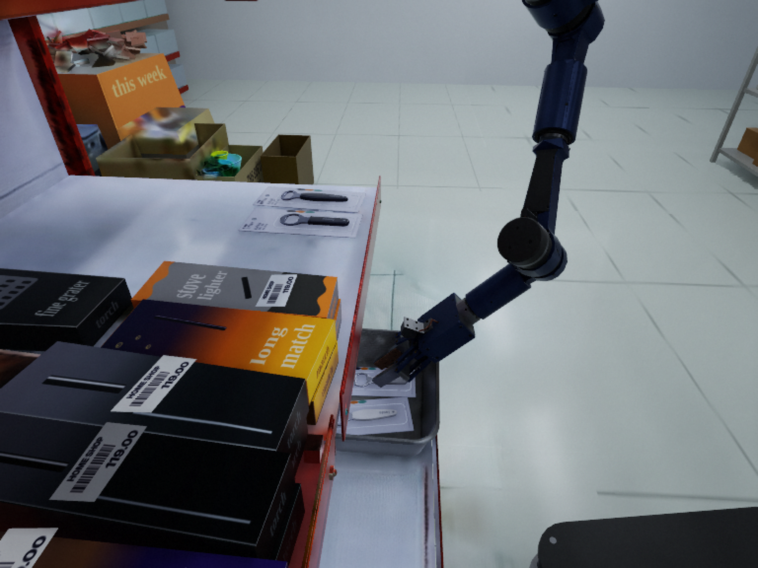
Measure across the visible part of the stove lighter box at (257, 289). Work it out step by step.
Physical size ≈ 18.2 cm
Endpoints: (145, 283), (338, 295)
Size in the image = sqrt((338 - 145)^2 + (295 - 283)^2) = 193 px
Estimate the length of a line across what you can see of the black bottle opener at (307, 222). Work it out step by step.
Physical size ≈ 16.2 cm
Endpoints: (245, 219), (359, 226)
Size in the image = sqrt((359 - 245)^2 + (226 - 219)^2) = 114 px
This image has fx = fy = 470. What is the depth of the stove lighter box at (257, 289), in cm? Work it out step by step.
Depth = focal length * physical size / size in the image = 470 * 18.2 / 193 = 44.3 cm
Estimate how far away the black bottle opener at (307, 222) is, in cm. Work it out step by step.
Depth = focal length * physical size / size in the image = 470 * 16.2 / 114 = 66.8 cm
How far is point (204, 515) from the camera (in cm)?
24.3
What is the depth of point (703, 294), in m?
2.134
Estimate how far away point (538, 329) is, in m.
1.923
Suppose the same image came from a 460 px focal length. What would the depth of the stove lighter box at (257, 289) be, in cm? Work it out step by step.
Depth = focal length * physical size / size in the image = 460 * 18.2 / 193 = 43.4 cm
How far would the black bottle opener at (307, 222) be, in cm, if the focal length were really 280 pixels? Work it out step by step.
Depth = focal length * physical size / size in the image = 280 * 16.2 / 114 = 39.8 cm
